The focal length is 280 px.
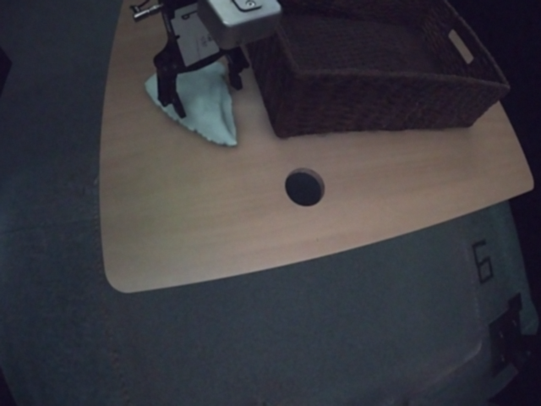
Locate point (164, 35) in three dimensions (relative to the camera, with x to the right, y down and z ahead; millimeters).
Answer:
(-175, -277, 375)

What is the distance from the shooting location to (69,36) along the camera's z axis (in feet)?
3.521

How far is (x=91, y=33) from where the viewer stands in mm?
1092

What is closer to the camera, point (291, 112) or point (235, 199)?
point (291, 112)

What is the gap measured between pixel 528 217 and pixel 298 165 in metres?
1.491

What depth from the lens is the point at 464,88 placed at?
27.7 cm

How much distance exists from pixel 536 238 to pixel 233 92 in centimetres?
160.0

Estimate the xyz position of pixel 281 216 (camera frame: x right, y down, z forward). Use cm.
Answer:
(1.2, 1.6, 31.5)

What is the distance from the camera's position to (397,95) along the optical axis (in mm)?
283

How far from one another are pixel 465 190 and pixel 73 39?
181.0 centimetres

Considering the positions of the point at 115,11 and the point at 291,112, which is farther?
the point at 115,11

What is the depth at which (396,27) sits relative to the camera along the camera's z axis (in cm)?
45.1

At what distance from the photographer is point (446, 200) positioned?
357mm

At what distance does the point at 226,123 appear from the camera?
1.089 feet

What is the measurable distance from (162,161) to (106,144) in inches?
3.40

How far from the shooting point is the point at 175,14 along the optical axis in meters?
0.200

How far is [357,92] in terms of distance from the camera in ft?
0.890

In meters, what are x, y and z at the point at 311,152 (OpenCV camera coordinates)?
(0.052, -0.064, 0.344)

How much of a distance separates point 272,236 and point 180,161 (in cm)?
14.1

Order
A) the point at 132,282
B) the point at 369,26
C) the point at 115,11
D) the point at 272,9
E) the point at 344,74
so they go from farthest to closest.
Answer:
the point at 115,11 > the point at 369,26 > the point at 132,282 > the point at 344,74 > the point at 272,9

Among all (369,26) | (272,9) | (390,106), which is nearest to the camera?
(272,9)

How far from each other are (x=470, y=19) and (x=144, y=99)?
6.410 ft

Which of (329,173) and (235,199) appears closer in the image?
(235,199)
